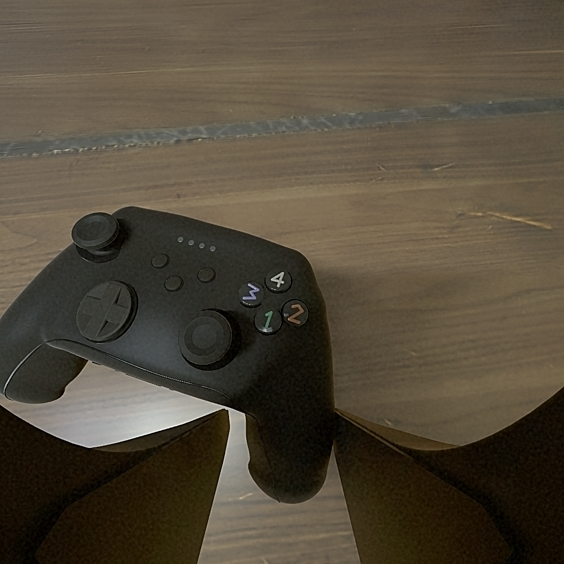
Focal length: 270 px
Is point 27,184 less than 400 millimeters from the camera? (yes/no) Yes.
Check which of the black controller near 203,282 and point 233,498 is farther from the camera. Point 233,498.
camera to point 98,99 distance pls 275 millimeters.
How far is point 302,525 from where the picture was taken? 165 millimeters.
